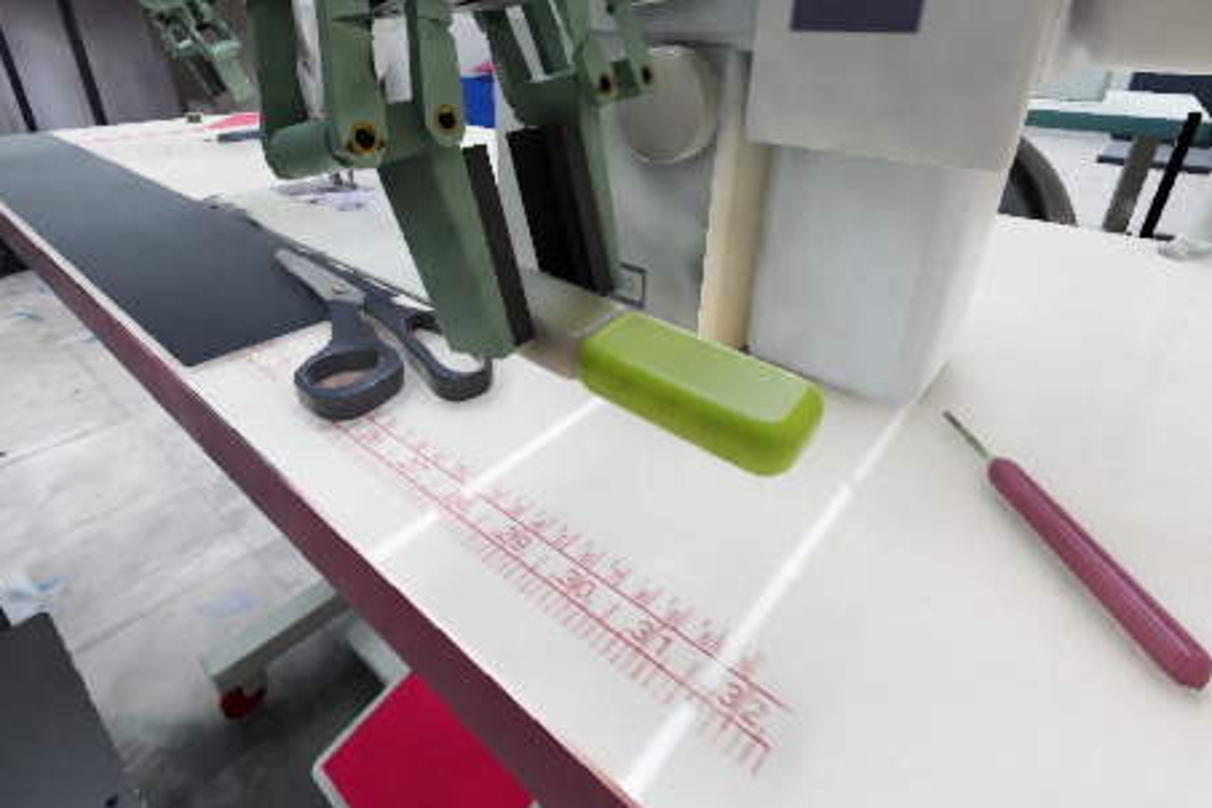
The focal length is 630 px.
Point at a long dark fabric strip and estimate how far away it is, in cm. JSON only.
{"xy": [244, 300], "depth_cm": 34.1}
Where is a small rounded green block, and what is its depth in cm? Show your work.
Location: (678, 381)
Edge pixels: (591, 334), (810, 444)
Size in the image = sqrt((810 - 591)**2 + (444 - 334)**2) = 245 px
True size ~ 5.7 cm
Depth = focal length * true size / size in the image = 630 * 5.7 / 245 = 14.7 cm
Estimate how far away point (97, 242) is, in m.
0.426
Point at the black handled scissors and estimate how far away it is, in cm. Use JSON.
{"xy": [362, 394], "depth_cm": 24.3}
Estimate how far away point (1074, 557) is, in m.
0.176
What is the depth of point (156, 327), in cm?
31.1
